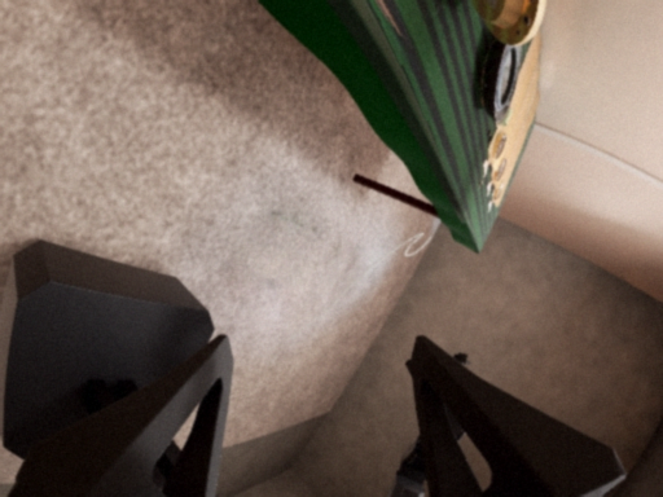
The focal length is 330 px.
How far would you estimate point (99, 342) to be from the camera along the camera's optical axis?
2.137ft

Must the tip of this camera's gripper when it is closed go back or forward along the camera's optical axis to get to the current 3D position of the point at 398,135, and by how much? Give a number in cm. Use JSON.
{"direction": "forward", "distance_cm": 42.2}

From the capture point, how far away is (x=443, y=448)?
0.277 ft

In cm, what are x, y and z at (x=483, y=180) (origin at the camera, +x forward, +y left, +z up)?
(87.2, -43.5, 19.4)

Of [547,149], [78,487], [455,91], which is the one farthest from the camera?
[547,149]

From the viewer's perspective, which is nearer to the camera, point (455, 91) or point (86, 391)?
point (455, 91)

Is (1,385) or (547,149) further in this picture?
(547,149)

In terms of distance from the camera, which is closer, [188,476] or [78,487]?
[78,487]

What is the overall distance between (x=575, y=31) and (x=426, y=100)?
1006 mm

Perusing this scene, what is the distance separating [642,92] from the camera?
768 millimetres

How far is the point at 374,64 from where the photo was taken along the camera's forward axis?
0.33 m

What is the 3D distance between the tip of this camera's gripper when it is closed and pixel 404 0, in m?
0.35

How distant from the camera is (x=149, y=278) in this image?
0.87 meters

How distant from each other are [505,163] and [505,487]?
1.11 metres

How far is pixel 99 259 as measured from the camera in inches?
29.76

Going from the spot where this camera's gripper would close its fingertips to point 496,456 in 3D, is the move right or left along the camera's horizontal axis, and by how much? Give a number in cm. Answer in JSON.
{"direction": "right", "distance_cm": 3.6}

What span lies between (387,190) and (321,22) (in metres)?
1.28

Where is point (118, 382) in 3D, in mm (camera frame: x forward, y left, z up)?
(730, 580, -365)

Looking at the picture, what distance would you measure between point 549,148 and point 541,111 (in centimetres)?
30.4

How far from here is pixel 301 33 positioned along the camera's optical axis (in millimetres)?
333

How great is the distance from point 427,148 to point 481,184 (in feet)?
1.44

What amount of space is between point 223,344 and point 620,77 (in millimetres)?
1484

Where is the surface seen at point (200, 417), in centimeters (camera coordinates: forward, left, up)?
(8.9, 4.1, -5.3)

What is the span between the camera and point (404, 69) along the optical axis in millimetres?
336

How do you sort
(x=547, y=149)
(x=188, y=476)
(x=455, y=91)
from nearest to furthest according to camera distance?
(x=188, y=476) < (x=455, y=91) < (x=547, y=149)

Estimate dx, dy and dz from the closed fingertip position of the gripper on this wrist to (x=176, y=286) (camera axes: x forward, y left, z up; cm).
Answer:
(83.9, 47.4, -8.3)

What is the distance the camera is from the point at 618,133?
105.4cm
